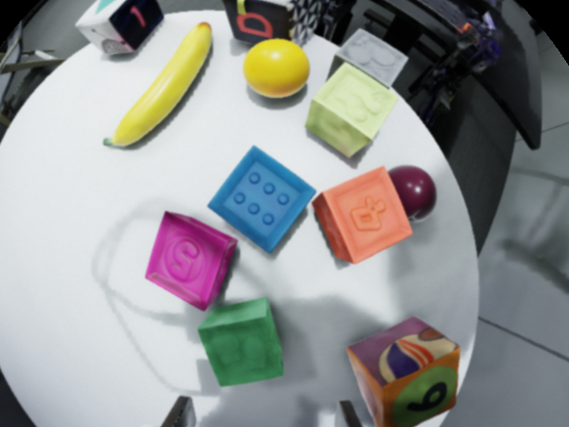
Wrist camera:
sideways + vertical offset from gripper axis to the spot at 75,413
35 cm to the left; 21 cm down
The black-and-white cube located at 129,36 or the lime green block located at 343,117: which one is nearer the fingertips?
the lime green block
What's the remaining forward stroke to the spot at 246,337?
5 cm
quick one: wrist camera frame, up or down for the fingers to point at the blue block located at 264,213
up
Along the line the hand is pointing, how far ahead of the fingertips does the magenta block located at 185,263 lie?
5 cm
